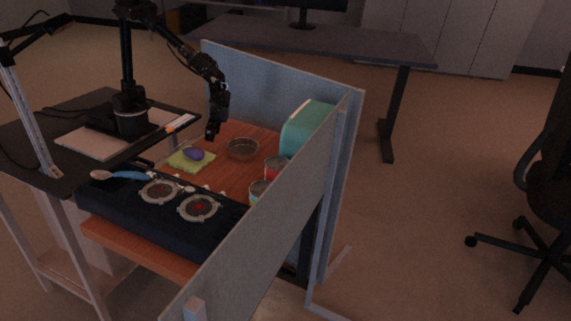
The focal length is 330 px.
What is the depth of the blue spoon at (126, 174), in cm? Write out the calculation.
Actual size ≈ 13.6 cm
Edges: (90, 174), (148, 175)
Apparent size = √((148 - 90)² + (175 - 174)²) = 58 px
Depth = focal length · actual size / apparent size = 330 · 13.6 / 58 = 77.4 cm
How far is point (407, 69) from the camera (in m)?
2.19
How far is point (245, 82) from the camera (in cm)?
120.7
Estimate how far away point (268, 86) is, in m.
1.15
